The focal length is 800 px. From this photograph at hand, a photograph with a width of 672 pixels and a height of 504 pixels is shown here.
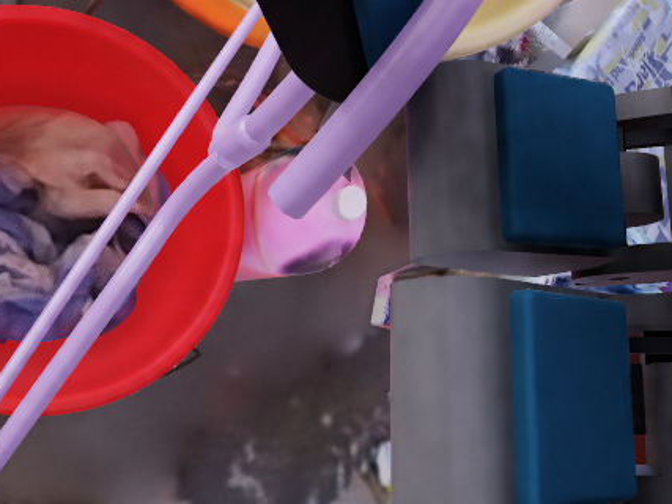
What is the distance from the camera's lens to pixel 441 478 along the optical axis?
78mm

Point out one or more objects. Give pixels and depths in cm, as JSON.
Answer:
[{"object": "light purple hanger", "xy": [224, 150], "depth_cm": 16.4}]

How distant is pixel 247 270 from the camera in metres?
0.831

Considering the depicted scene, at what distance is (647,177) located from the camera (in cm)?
11.6

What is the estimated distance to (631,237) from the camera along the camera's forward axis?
53.95 inches

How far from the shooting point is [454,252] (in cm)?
9.8

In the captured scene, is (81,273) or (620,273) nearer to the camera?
(620,273)

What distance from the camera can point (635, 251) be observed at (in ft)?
0.371

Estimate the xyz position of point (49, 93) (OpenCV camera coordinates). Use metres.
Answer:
(-0.285, -0.157, 0.794)

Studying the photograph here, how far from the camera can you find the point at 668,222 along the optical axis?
1391mm

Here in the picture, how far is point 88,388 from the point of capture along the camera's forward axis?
66.3 cm

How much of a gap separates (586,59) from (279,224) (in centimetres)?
84.2

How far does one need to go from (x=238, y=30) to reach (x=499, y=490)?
0.280 metres

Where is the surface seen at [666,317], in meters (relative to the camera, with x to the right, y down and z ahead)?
(0.041, 0.008, 0.100)

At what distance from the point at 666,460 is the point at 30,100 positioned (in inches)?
31.86

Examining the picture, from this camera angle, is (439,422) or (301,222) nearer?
(439,422)

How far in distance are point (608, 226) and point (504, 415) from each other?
0.035 m

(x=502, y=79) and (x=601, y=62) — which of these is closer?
(x=502, y=79)
